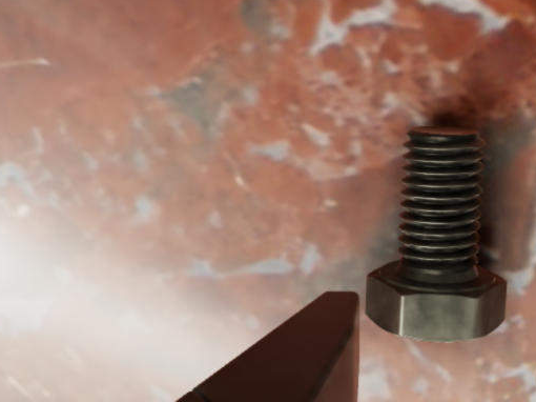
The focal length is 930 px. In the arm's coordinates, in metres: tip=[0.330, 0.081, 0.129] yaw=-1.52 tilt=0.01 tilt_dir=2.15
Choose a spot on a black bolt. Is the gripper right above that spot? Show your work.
Black bolt: pixel (412, 302)
Where the gripper would land: (446, 216)
Gap right in the picture ~ -0.006 m
Gap up in the picture ~ -0.012 m
Picture right, in the arm's axes = (cos(yaw), sin(yaw)) = (cos(-1.52), sin(-1.52)) = (0.051, -0.999)
Picture up, in the arm's axes = (-sin(yaw), cos(yaw)) = (0.999, 0.051)
Move = gap right * picture right + gap up * picture up = -0.006 * (0.051, -0.999) + (-0.012) * (0.999, 0.051) = (-0.012, 0.005) m
Goal = tip + move = (0.330, 0.081) + (-0.012, 0.005) = (0.318, 0.086) m
Length of the move = sqrt((-0.012)**2 + 0.005**2) = 0.013 m
Lined up (within 0.02 m)? 0.013 < 0.02, so yes
